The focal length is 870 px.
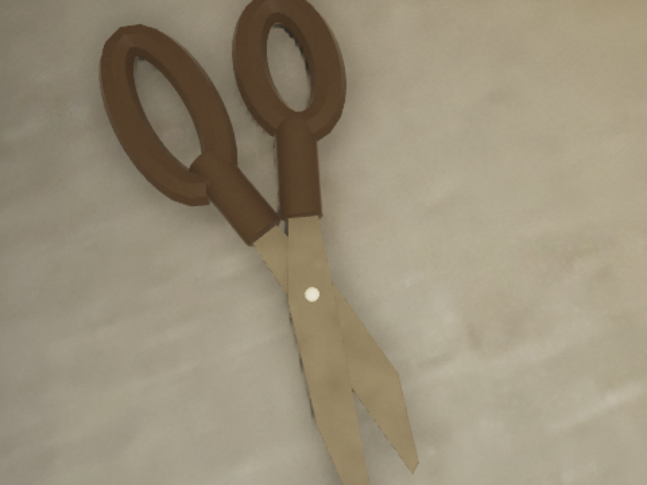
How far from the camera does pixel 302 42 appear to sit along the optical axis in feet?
0.845

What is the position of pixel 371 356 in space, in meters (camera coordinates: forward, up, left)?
(0.238, -0.031, -0.013)

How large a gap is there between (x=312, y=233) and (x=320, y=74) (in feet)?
0.154

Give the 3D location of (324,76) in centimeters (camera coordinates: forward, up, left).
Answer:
(25.2, 4.8, 0.0)

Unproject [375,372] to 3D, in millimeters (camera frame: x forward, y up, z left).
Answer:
(237, -35, -14)

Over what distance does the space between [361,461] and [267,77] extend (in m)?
0.111

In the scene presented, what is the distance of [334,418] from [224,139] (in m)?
0.084

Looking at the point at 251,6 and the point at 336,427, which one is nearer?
the point at 336,427

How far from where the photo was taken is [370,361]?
9.36 inches

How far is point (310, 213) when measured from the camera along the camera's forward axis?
242mm

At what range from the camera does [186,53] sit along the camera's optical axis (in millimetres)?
255

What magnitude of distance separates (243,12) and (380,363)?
4.33 inches

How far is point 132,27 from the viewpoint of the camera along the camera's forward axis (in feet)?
0.840

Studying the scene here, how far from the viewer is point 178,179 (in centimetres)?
24.4

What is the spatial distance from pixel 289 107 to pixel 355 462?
0.334ft

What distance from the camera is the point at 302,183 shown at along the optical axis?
0.797 ft

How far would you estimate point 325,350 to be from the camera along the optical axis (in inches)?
9.31

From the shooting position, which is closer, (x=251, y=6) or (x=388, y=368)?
(x=388, y=368)

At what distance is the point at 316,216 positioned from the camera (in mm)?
245

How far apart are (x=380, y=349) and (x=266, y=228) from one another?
46mm
